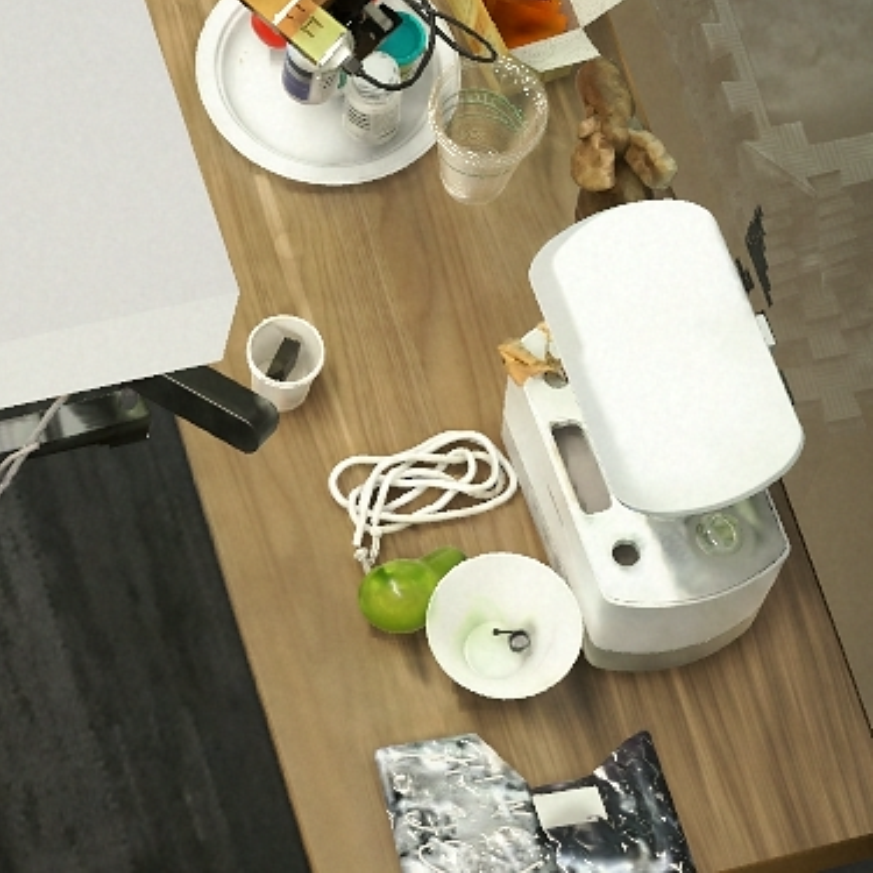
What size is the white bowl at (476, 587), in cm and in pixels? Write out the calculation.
Real span ≈ 12.1 cm
Edge pixels: (426, 626), (582, 626)
Span in the image = 582 − 426 = 156 px
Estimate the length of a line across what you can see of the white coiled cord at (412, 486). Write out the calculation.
Real span ≈ 13.1 cm
Edge pixels: (351, 519), (493, 444)
Span in the image = √((493 − 351)² + (519 − 444)²) = 161 px
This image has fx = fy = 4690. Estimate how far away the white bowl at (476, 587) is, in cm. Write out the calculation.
Distance = focal length × real span / span in the image = 4690 × 12.1 / 156 = 363.8 cm
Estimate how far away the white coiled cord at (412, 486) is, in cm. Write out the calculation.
Distance = focal length × real span / span in the image = 4690 × 13.1 / 161 = 381.6 cm
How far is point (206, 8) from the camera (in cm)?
393.9
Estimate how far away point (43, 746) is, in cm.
477.5
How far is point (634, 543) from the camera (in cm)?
357.3
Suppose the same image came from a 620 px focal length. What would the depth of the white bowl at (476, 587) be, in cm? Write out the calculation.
Distance = focal length × real span / span in the image = 620 × 12.1 / 156 = 48.1 cm
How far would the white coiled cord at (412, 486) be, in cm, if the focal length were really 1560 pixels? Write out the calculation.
Distance = focal length × real span / span in the image = 1560 × 13.1 / 161 = 126.9 cm
